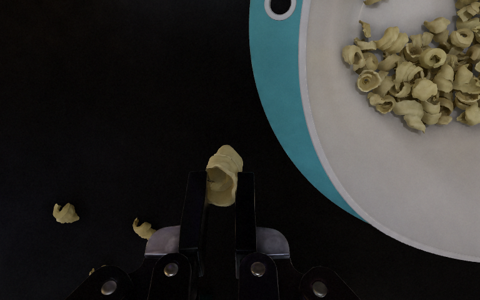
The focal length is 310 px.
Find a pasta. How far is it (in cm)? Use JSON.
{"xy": [427, 86], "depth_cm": 27.3}
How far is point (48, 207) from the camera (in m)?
0.366
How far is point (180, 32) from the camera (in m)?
0.296
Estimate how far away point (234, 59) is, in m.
0.306
